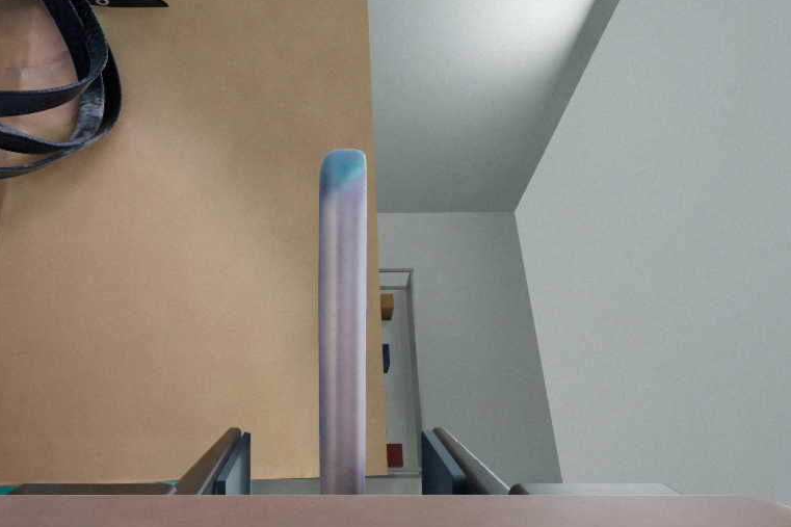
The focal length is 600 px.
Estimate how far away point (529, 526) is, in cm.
7.0
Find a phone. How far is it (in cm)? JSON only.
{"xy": [343, 433], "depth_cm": 14.8}
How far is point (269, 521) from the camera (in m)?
0.07
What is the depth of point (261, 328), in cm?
43.8
